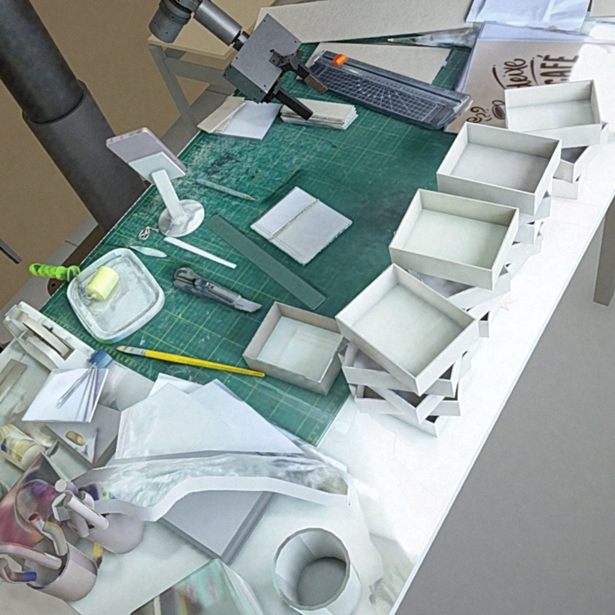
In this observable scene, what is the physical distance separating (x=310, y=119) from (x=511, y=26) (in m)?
0.407

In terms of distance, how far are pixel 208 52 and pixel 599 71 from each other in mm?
1157

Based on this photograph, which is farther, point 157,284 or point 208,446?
point 157,284

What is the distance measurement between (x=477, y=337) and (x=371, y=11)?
91.2 cm

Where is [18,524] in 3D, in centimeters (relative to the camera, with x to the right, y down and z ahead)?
(-39.6, 29.7, 96.8)

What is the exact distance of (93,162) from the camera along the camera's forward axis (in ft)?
5.345

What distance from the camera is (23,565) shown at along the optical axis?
0.899m

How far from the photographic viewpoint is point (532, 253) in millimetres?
1028

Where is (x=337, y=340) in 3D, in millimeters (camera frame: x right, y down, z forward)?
(46, 50, 1071)

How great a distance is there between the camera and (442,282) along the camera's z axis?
0.941 meters

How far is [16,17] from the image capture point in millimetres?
1361

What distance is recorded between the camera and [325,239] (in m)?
1.189

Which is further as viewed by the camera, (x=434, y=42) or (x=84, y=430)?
(x=434, y=42)

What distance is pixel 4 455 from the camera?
1065 millimetres

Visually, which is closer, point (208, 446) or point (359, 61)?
point (208, 446)

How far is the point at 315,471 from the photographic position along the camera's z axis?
89.6 centimetres

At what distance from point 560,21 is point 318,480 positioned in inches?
36.58
